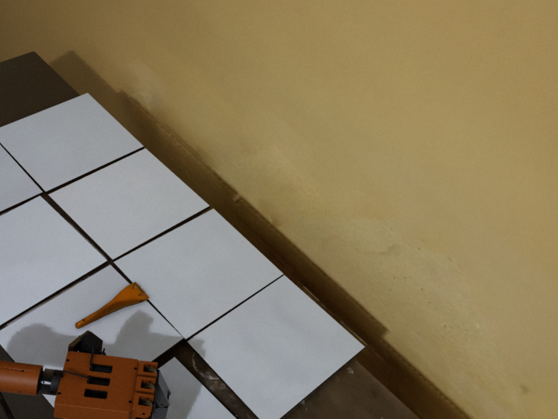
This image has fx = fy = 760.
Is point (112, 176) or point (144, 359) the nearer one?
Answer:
point (144, 359)
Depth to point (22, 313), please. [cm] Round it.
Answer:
approximately 159 cm
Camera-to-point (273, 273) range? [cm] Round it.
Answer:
approximately 176 cm
